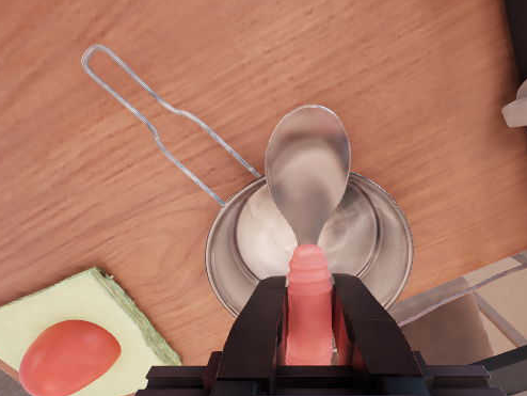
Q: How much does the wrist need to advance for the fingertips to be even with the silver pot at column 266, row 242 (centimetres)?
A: 3.6 cm
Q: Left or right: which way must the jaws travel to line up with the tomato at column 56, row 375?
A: left
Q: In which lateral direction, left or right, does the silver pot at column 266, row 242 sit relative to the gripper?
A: left
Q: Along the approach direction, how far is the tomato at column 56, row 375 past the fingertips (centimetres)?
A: 0.6 cm
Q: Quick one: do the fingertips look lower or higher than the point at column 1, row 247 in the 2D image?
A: lower
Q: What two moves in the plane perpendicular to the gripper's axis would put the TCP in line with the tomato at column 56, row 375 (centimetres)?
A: left 14.8 cm and down 6.7 cm
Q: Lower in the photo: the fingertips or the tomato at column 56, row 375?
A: the tomato at column 56, row 375
